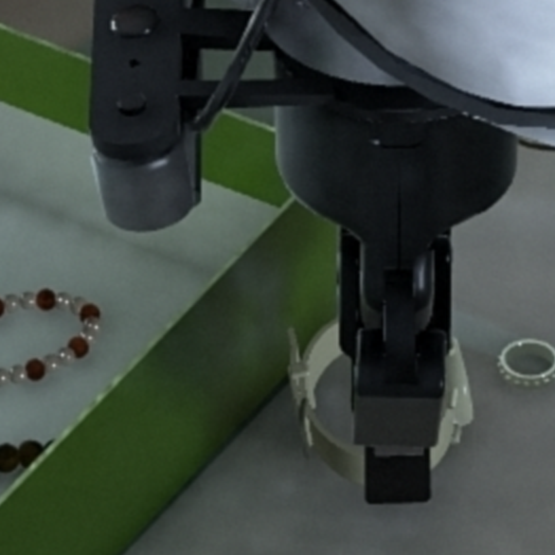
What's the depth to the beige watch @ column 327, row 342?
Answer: 1.50 m
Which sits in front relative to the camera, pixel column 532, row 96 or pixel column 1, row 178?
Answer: Pixel column 532, row 96
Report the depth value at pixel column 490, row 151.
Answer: 1.34 m
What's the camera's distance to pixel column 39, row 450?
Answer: 1.47 m
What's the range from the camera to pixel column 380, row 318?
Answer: 1.37 m
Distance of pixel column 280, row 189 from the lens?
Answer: 1.50 m
